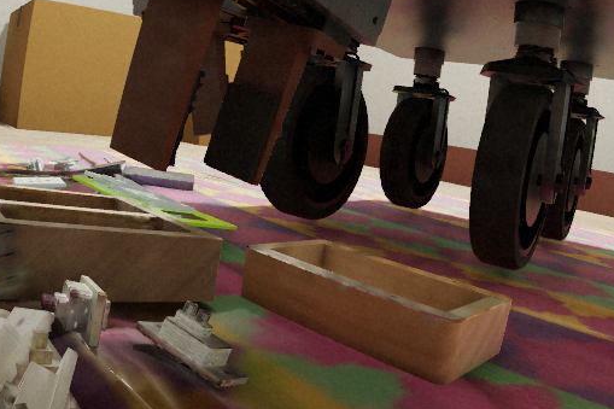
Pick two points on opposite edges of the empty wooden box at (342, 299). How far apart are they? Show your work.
Physical size ≈ 17.4 cm
Endpoints: (243, 269), (500, 349)
Apparent size = sqrt((500 - 243)^2 + (349 - 269)^2) = 269 px
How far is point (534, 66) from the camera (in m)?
0.483
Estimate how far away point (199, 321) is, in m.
0.249
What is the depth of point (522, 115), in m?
0.461
